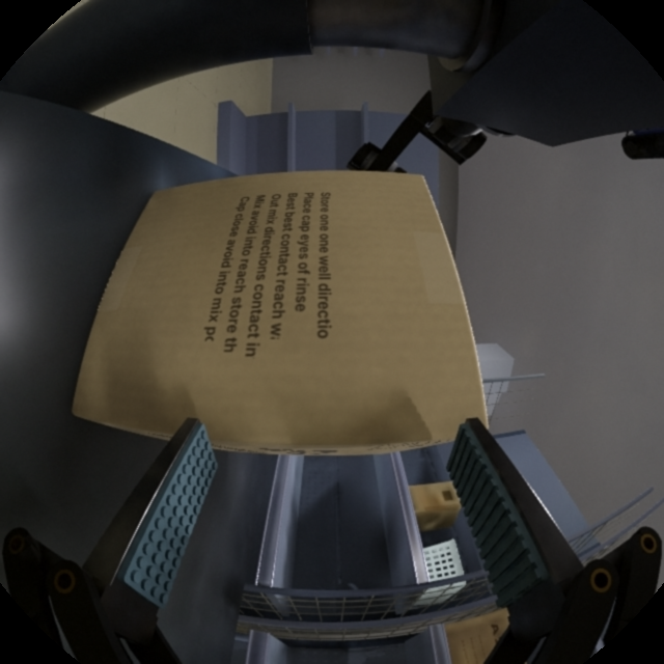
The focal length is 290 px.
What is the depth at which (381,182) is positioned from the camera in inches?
7.03

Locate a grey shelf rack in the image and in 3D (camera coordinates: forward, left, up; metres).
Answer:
[309, 652], at (0.370, 0.053, -0.761)

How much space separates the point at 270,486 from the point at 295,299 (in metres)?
1.034

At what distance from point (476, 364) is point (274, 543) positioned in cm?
59.5

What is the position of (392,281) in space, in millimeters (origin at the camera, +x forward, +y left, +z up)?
(141, -31, 25)

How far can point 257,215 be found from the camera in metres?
0.164

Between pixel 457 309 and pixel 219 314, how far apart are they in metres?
0.118

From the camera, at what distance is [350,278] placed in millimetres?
142

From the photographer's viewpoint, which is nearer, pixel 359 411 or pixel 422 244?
pixel 359 411

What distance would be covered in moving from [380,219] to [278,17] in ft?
0.676

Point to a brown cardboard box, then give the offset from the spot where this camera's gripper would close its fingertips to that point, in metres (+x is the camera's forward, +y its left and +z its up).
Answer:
(216, 334), offset (0.024, 0.055, 0.035)

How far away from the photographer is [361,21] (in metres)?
0.141

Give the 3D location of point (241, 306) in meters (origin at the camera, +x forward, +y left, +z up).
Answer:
(0.135, 0.044, 0.012)

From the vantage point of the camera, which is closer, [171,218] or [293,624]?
[171,218]

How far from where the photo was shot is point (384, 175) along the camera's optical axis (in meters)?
0.182

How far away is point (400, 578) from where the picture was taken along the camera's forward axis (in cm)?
51.1

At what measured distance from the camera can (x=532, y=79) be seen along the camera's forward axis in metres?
0.152

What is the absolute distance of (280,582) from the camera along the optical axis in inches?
18.25
